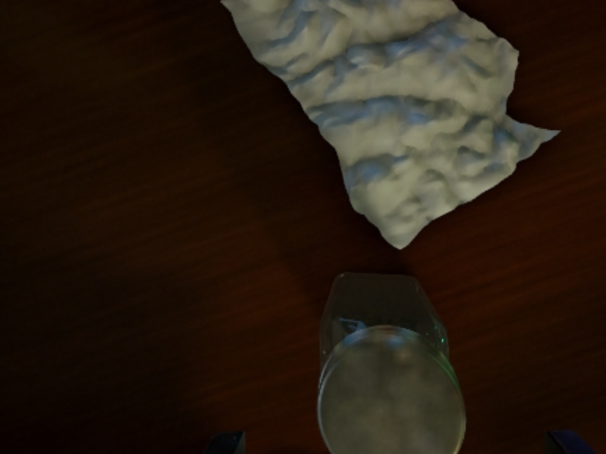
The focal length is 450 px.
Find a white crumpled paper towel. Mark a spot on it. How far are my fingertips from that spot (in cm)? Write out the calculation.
Where the fingertips would meet: at (391, 448), depth ≈ 11.8 cm
White crumpled paper towel: at (422, 118), depth ≈ 20.7 cm
Forward = object depth - fingertip depth = 20.7 - 11.8 = 8.9 cm
Right of the fingertips ≈ 2.3 cm
Down from the fingertips ≈ -11.1 cm
Total distance = √(forward² + right² + down²) = √(8.9² + 2.3² + (-11.1)²) = 14.4 cm
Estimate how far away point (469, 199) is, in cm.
22.2
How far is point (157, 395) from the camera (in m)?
0.24
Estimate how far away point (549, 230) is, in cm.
23.2
